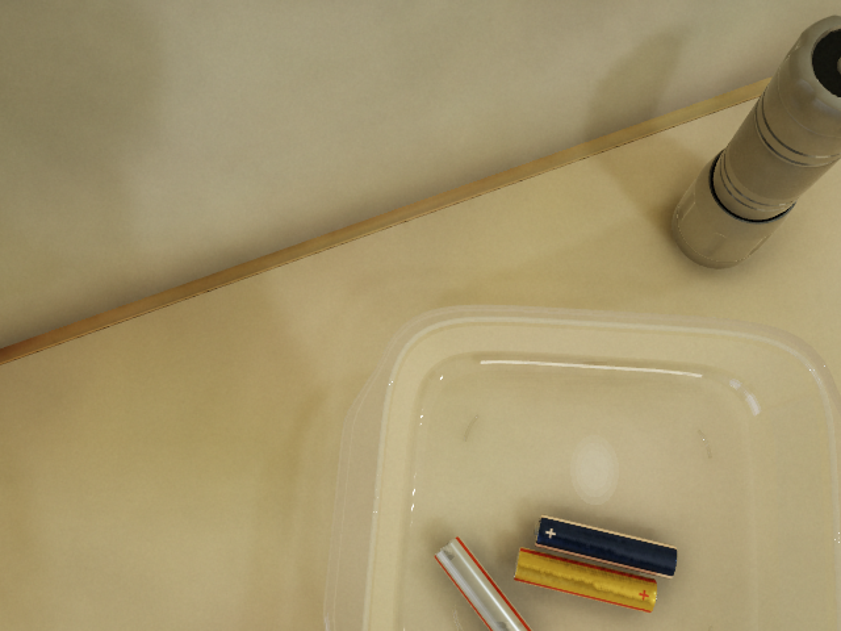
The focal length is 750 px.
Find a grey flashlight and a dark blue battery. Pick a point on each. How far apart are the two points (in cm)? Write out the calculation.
Grey flashlight: at (733, 199), depth ≈ 21.8 cm
Dark blue battery: at (590, 538), depth ≈ 23.2 cm
Difference across the image ≈ 11.1 cm
Depth difference = 23.2 − 21.8 = 1.4 cm
Straight-line distance = √(difference across the image² + depth difference²) = √(11.1² + 1.4²) = 11.2 cm
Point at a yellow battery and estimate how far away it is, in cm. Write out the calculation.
Position in the image: (551, 573)
Edge pixels: (515, 563), (656, 597)
Size in the image = √((656 − 515)² + (597 − 563)²) = 145 px
Actual size ≈ 4.4 cm
Distance = focal length × actual size ÷ size in the image = 750 × 4.4 ÷ 145 = 22.8 cm
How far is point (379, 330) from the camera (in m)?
0.26
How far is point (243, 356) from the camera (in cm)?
26.4
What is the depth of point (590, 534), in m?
0.23
